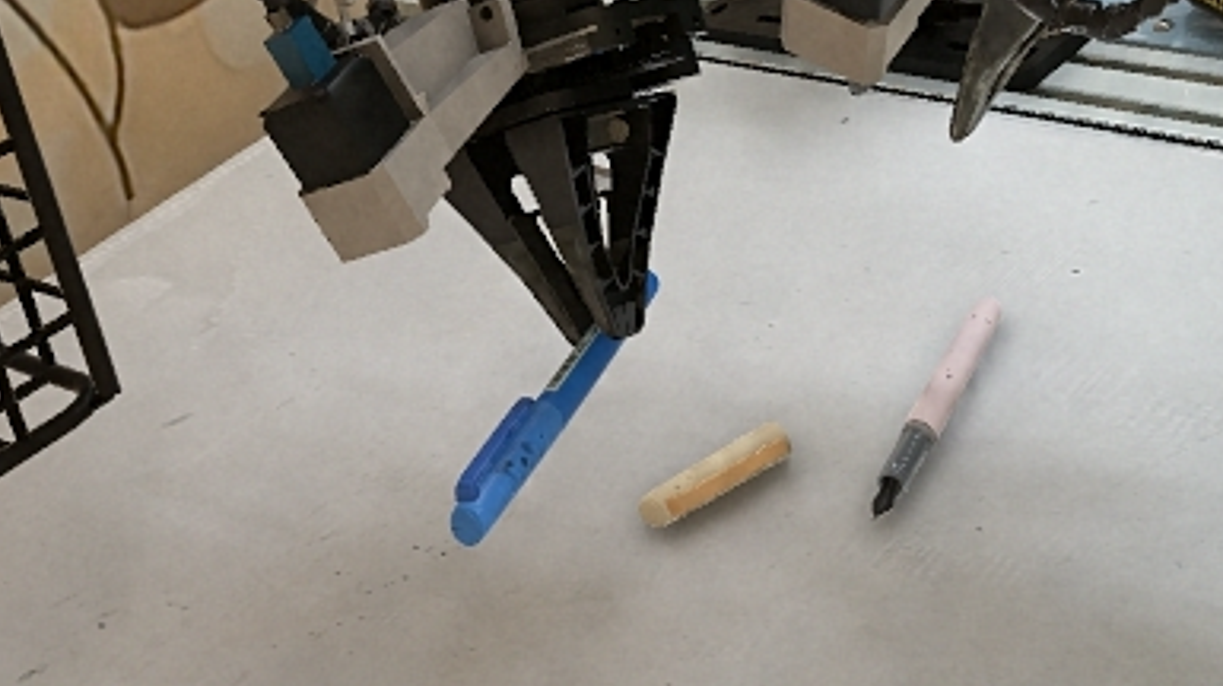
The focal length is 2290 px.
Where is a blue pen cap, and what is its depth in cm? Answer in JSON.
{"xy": [535, 427], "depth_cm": 68.4}
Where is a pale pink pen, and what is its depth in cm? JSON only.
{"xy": [922, 433], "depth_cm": 76.7}
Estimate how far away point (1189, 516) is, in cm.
71.3
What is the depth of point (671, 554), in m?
0.759
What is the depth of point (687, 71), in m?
0.727
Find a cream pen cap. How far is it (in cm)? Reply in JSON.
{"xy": [668, 509], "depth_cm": 76.6}
